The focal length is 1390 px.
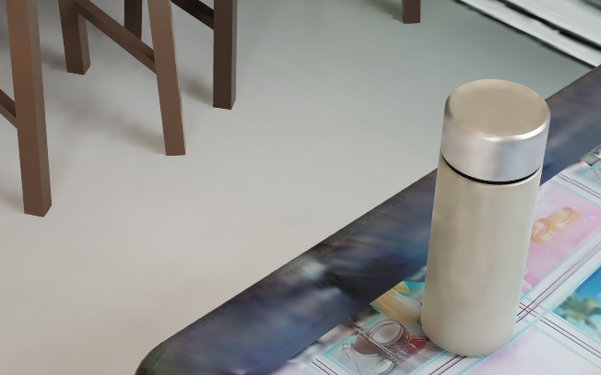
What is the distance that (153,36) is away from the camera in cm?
213.0

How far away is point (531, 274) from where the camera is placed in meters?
1.010

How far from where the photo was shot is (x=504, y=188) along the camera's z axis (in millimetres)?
850

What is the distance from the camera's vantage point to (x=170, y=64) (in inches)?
85.13

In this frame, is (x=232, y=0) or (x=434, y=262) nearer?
(x=434, y=262)

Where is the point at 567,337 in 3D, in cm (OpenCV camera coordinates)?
(18.5, 10.4, 95.9)

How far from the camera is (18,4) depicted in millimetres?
1933

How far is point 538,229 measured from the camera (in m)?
1.050

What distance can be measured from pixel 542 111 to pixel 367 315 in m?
0.209

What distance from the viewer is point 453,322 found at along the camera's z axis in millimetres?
924

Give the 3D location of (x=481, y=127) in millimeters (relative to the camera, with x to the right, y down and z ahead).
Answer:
(109, -36, 834)

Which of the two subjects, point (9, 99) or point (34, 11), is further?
point (9, 99)

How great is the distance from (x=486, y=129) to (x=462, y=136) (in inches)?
0.60

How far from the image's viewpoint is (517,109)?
2.790 feet

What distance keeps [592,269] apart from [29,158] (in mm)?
1237

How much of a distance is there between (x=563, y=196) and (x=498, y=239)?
0.225 m

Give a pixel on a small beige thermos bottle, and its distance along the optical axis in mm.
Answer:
(475, 300), 907 mm

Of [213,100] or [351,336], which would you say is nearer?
[351,336]
